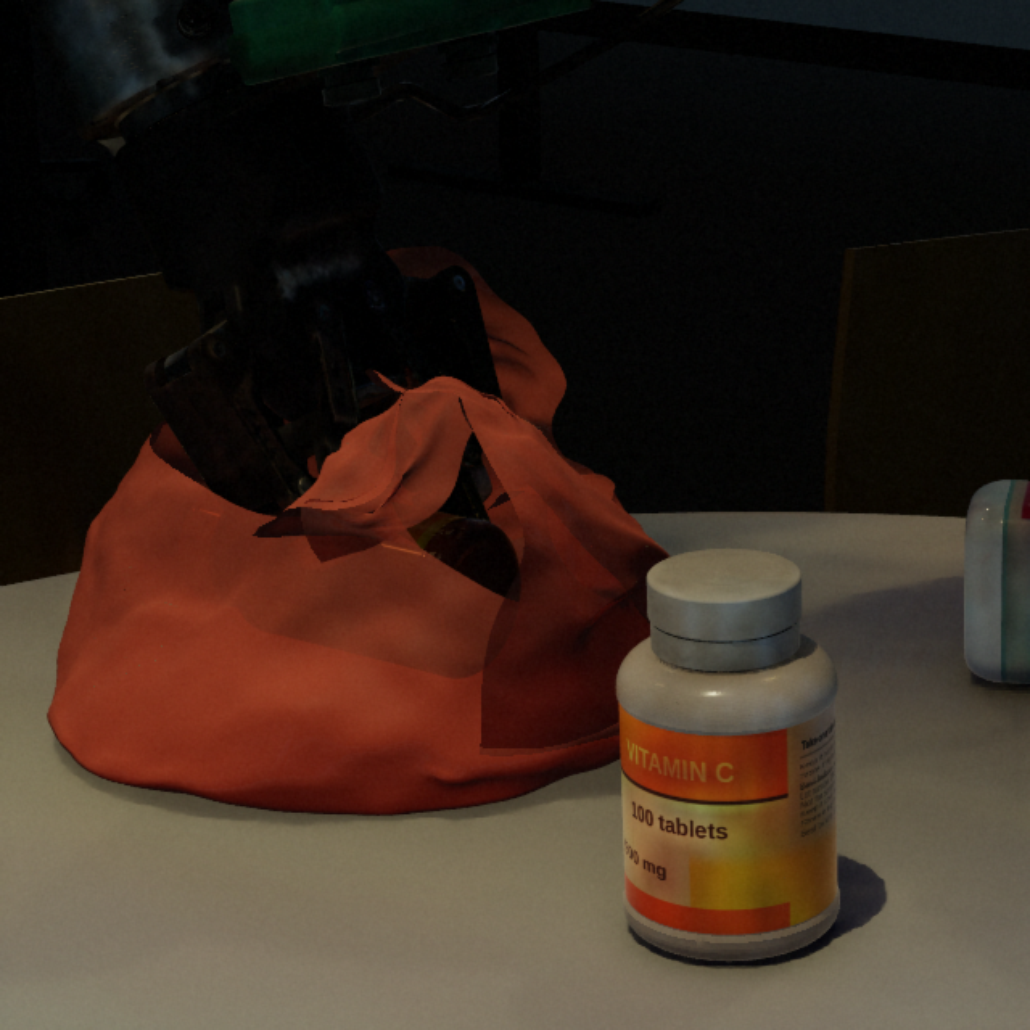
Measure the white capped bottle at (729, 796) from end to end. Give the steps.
True size ≈ 7.6 cm
Edges: (727, 671), (733, 960)
Apparent size = sqrt((733 - 727)^2 + (960 - 671)^2) = 289 px
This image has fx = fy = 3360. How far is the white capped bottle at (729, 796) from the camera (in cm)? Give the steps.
Distance from the camera = focal length * true size / apparent size = 3360 * 7.6 / 289 = 88.4 cm
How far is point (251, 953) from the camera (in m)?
0.881
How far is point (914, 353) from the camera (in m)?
2.042
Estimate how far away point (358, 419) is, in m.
1.079
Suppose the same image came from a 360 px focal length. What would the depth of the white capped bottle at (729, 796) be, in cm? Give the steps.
Distance from the camera = focal length * true size / apparent size = 360 * 7.6 / 289 = 9.5 cm
